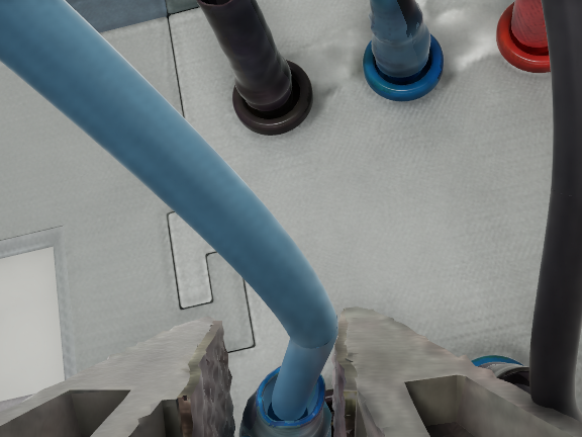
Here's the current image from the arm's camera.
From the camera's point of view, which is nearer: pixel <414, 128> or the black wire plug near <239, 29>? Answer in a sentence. Checking pixel <414, 128> against the black wire plug near <239, 29>, the one with less depth is the black wire plug near <239, 29>.
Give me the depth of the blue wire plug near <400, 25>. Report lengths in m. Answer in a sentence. The distance from the camera to the blue wire plug near <400, 25> is 0.113 metres.
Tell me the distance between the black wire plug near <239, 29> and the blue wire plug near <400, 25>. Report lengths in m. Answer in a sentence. The actual distance between the black wire plug near <239, 29> and the blue wire plug near <400, 25> is close to 0.024 metres.
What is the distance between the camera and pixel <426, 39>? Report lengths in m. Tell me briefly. The scene depth at pixel <426, 39> is 0.120 metres.
